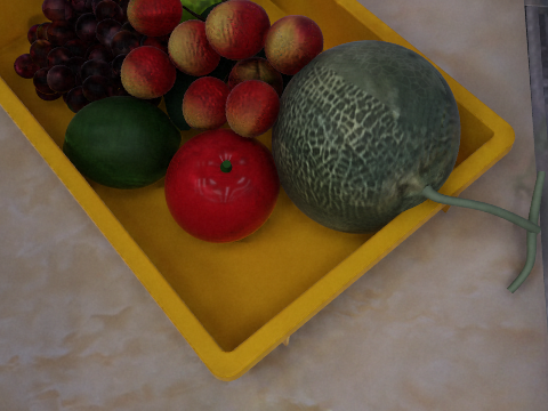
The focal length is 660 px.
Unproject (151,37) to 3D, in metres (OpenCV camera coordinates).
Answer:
(-0.088, -0.121, 0.478)

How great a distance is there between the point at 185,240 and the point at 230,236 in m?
0.04

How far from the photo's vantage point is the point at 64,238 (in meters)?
0.49

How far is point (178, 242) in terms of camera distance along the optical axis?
474 millimetres

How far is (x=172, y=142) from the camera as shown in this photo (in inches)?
18.64

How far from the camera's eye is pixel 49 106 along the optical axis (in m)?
0.54

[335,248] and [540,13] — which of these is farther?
[540,13]

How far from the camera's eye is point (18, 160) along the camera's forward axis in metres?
0.52

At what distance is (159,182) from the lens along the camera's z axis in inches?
19.61

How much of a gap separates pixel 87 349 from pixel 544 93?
40.5 cm

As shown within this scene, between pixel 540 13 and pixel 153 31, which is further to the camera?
pixel 540 13

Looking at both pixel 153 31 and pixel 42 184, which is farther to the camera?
pixel 42 184

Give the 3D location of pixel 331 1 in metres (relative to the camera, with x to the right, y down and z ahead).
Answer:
(0.044, -0.154, 0.502)

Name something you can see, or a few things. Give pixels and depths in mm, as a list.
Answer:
- grey green melon (354,137): 385 mm
- red round fruit (230,167): 427 mm

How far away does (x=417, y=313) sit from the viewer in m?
0.45

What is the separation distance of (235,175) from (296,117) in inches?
2.20

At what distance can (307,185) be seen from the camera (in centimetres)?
41.8

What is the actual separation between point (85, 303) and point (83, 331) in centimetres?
2.1
